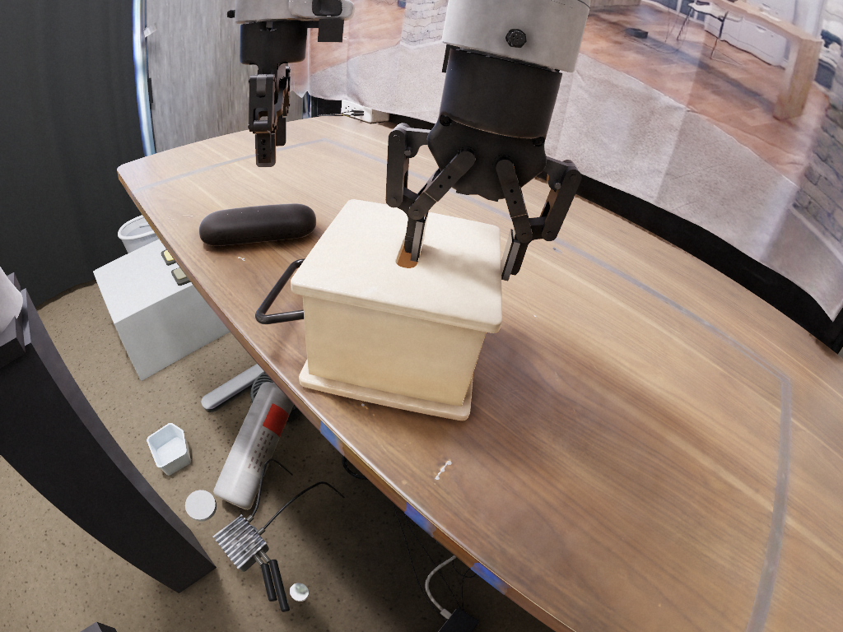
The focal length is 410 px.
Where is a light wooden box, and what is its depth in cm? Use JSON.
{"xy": [356, 333], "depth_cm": 30.4}
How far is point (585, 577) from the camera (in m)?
0.238
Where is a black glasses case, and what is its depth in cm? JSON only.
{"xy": [227, 220], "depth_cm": 48.4}
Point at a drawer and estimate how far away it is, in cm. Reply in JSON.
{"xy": [285, 316], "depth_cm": 33.4}
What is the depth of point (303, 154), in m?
0.801
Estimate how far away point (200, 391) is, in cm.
132.0
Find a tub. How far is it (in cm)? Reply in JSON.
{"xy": [170, 443], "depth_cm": 113.2}
